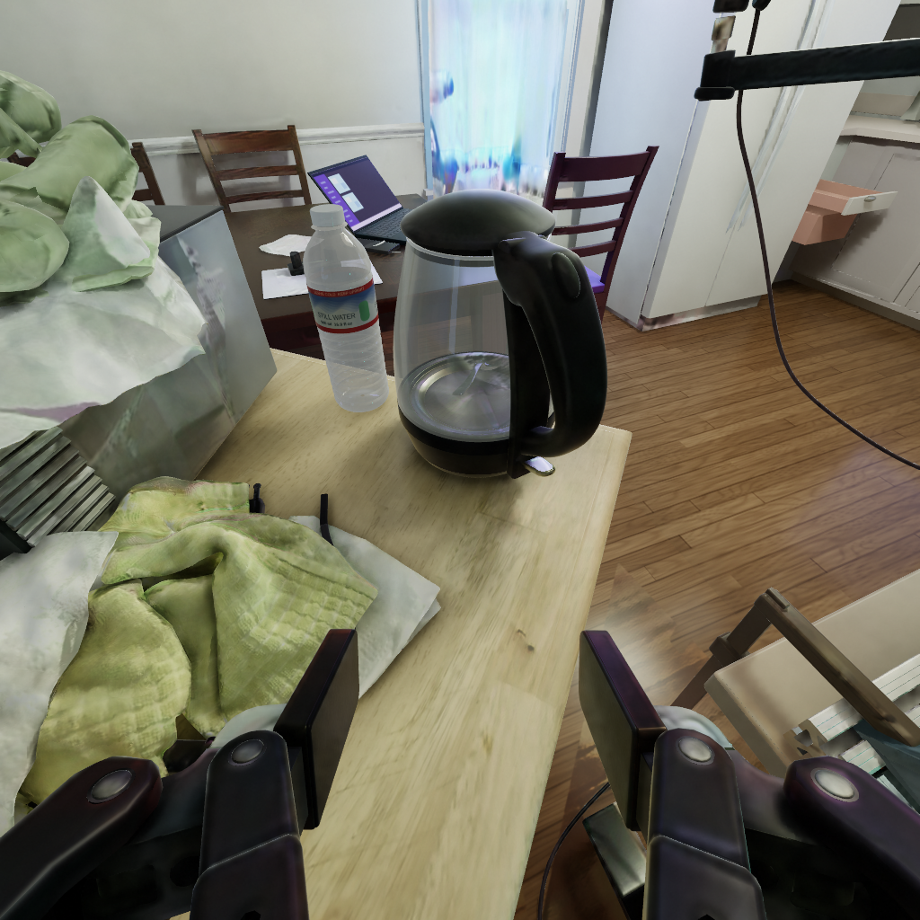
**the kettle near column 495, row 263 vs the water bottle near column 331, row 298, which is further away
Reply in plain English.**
Of the kettle near column 495, row 263 and the water bottle near column 331, row 298, the more distant from the viewpoint is the water bottle.

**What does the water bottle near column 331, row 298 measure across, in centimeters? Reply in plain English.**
The physical width of the water bottle near column 331, row 298 comes out to 6.2 centimeters.

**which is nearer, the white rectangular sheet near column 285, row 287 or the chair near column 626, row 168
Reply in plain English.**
In the depth comparison of the white rectangular sheet near column 285, row 287 and the chair near column 626, row 168, the closer one is the white rectangular sheet.

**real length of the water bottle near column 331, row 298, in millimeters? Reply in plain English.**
The span of the water bottle near column 331, row 298 along its longest direction is 183 millimeters.

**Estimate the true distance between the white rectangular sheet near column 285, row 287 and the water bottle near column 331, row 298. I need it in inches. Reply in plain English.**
The estimated distance from the water bottle near column 331, row 298 to the white rectangular sheet near column 285, row 287 is 33.9 inches.

